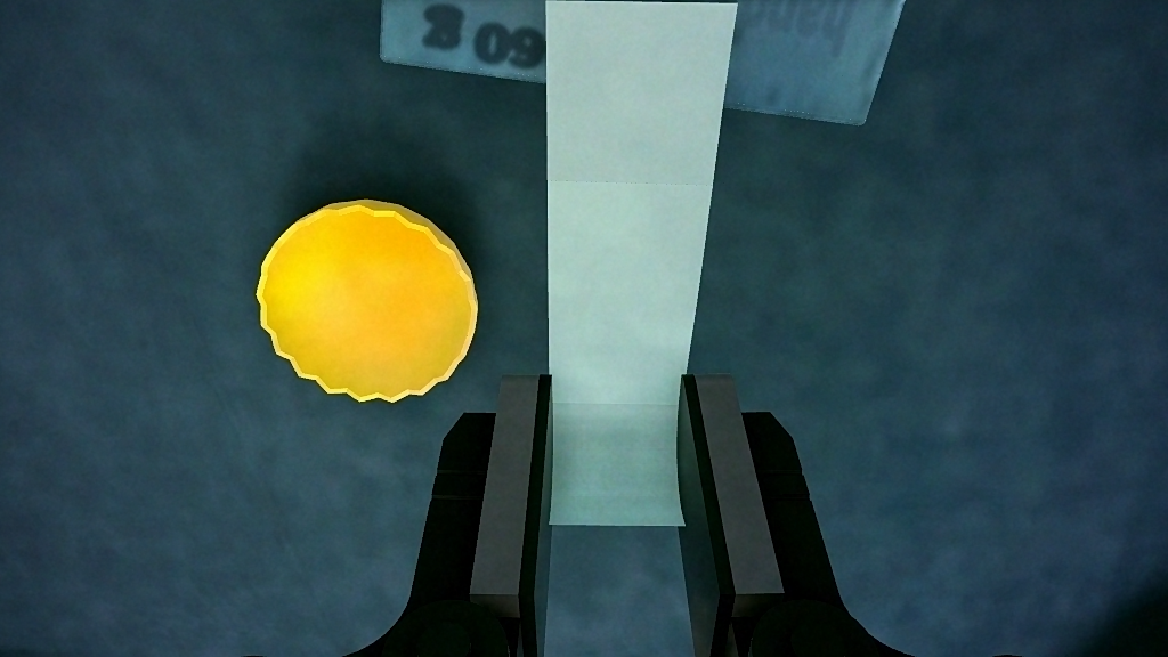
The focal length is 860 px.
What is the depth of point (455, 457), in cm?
10.8
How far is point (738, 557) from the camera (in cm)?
9.1
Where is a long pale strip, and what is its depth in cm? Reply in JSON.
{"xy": [613, 278], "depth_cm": 10.5}
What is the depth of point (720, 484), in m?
0.10
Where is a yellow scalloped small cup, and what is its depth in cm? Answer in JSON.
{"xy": [395, 281], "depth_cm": 20.7}
